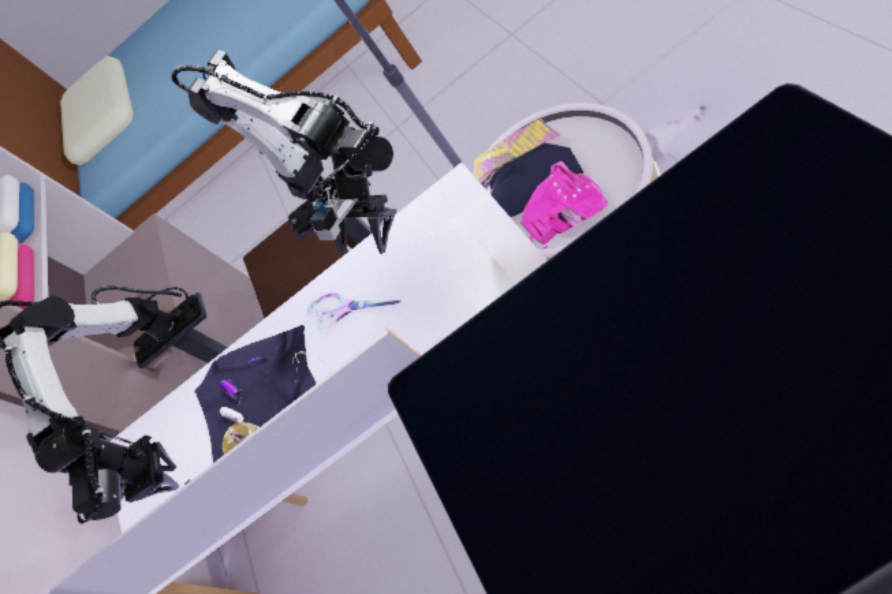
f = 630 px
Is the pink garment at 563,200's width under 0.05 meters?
no
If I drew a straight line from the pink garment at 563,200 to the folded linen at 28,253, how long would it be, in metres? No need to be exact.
Somewhere around 1.4 meters.
